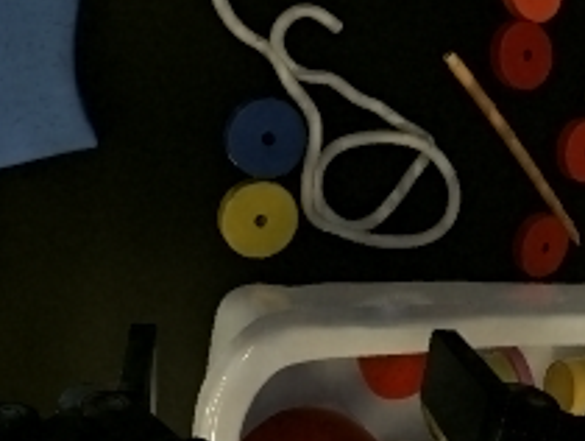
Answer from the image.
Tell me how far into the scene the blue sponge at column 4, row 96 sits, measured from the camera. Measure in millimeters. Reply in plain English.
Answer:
That's 229 mm.
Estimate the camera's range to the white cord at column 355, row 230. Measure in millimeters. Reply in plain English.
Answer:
The camera is 302 mm from the white cord at column 355, row 230.
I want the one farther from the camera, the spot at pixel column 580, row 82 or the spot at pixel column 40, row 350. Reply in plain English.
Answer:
The spot at pixel column 580, row 82, it's more distant.
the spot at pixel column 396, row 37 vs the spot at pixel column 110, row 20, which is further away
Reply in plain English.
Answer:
The spot at pixel column 396, row 37, it's more distant.
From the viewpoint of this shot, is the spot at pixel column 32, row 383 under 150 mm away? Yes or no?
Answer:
no
